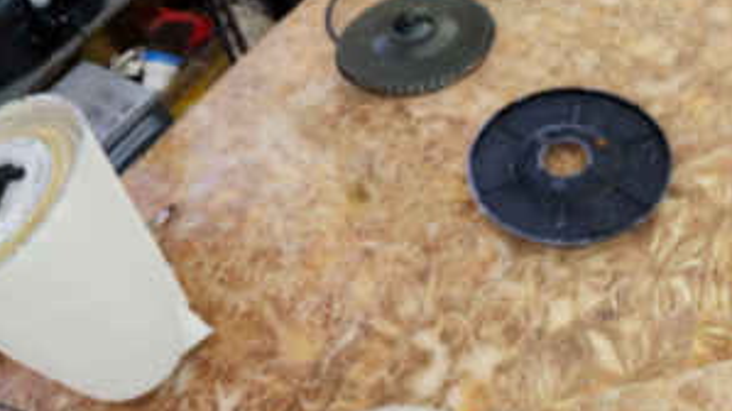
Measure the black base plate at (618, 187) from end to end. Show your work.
True size ≈ 16.4 cm
Endpoints: (467, 167), (672, 167)
Size in the image = 672 - 467 = 205 px
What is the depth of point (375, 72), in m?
0.654
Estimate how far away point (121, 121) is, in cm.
152.2
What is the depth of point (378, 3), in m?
0.715
